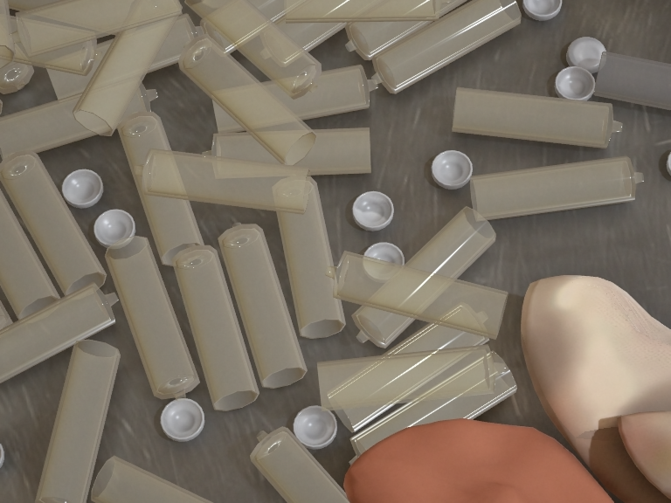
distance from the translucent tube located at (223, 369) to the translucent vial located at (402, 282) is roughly 2.3 inches
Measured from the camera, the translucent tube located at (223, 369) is 18.5 inches away.
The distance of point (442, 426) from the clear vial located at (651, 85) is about 5.5 inches.
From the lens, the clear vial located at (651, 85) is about 20.0 inches away.
